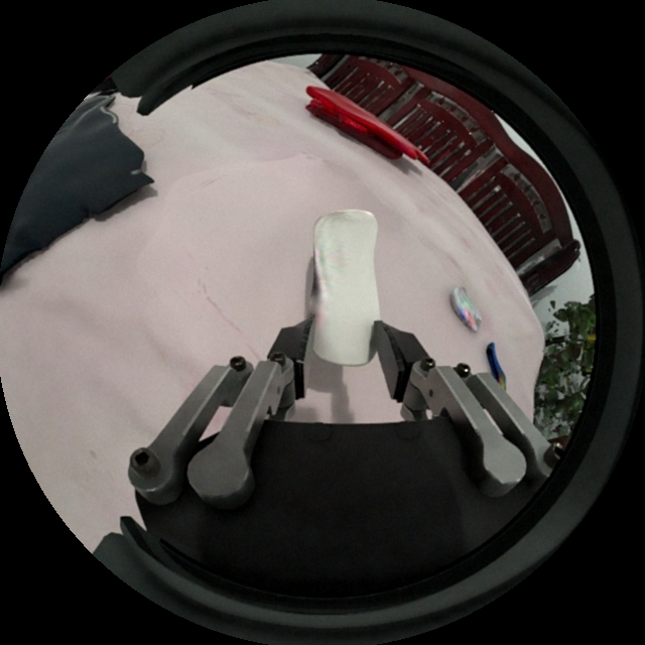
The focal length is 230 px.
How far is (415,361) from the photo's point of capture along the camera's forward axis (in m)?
0.078

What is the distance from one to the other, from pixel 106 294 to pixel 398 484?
0.248 meters

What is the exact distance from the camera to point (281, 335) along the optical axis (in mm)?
96

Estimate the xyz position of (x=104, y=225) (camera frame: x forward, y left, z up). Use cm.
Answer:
(15.2, 24.9, 11.1)

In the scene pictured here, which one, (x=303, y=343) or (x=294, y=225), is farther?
(x=294, y=225)

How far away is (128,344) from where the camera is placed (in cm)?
14.1

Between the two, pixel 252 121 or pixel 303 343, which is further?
pixel 252 121

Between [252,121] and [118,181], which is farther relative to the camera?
[252,121]

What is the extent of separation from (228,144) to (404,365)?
0.416m

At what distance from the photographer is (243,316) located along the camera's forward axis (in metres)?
0.202

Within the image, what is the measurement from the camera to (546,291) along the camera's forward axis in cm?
78.4

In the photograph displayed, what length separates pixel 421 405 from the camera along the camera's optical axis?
7.2cm

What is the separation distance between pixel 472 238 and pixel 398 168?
0.307 meters

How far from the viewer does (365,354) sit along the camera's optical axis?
0.124 m

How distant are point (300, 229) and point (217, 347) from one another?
0.181 metres

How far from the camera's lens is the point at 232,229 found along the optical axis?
23.0 centimetres

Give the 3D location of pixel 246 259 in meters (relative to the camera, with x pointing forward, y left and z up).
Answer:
(0.225, 0.081, 0.067)
